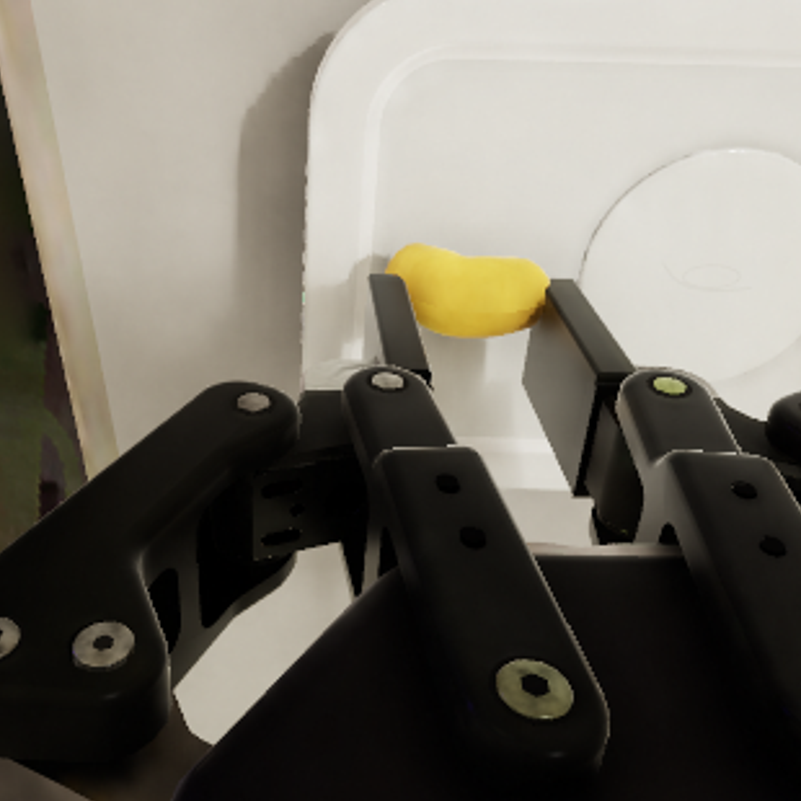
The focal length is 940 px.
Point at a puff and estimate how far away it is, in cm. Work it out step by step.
Pixel: (481, 282)
Edge pixels: (406, 285), (542, 305)
Size in pixels = √((542 - 406)² + (305 - 285)²) = 137 px
Real size ≈ 2.4 cm
Depth = focal length × real size / size in pixels = 940 × 2.4 / 137 = 16.5 cm
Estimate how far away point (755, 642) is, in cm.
8.0
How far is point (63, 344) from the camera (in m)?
0.233
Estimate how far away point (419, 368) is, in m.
0.134
